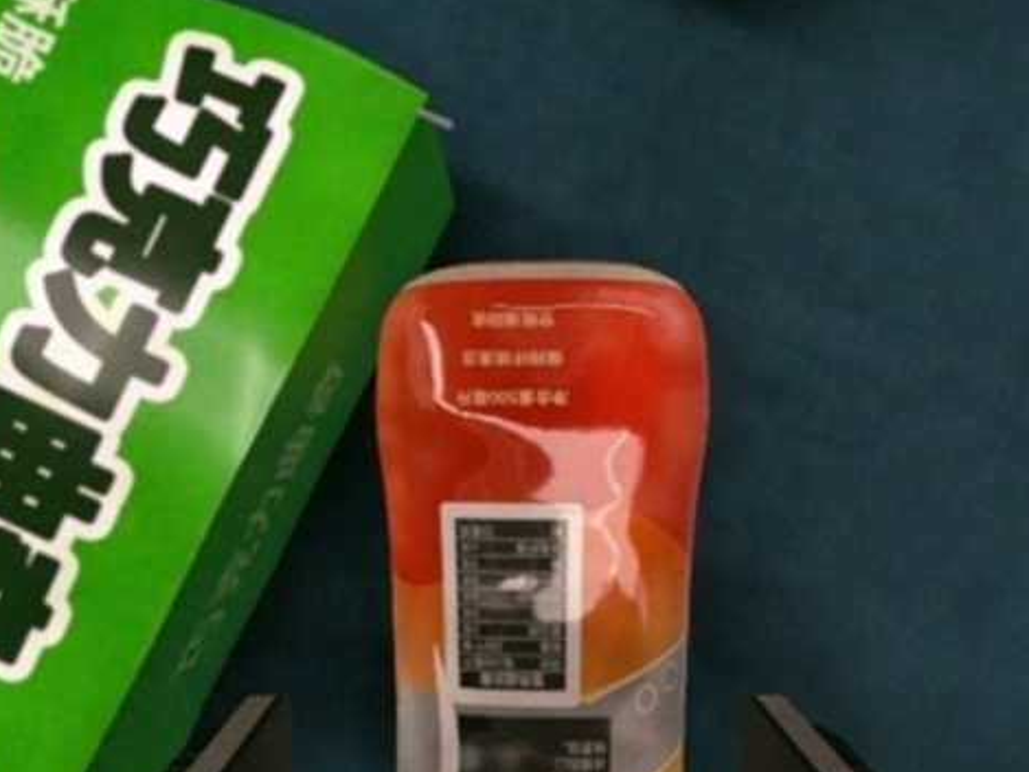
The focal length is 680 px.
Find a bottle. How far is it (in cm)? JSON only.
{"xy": [571, 387], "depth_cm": 10.7}
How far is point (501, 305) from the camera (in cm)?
10.9
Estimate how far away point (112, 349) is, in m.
0.11
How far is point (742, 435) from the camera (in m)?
0.17
